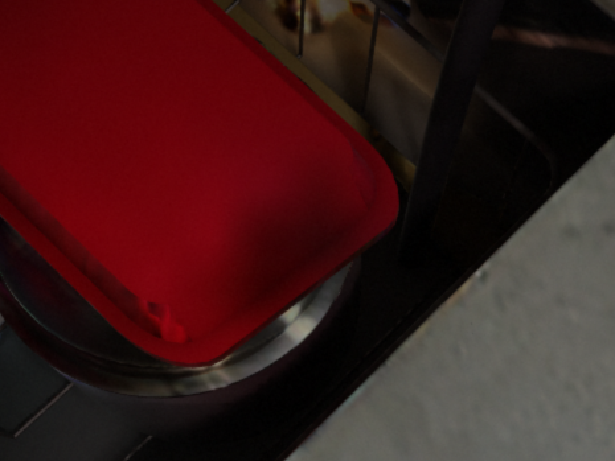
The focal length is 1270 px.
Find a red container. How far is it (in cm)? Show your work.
Pixel: (210, 180)
Edge pixels: (23, 238), (236, 23)
Size in pixels = √((236 − 23)² + (238 − 23)²) = 303 px
Actual size ≈ 12.8 cm
Distance from the camera = focal length × actual size / size in pixels = 1270 × 12.8 / 303 = 53.7 cm
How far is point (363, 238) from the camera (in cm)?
51.5
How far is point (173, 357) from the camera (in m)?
0.50
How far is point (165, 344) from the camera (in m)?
0.50
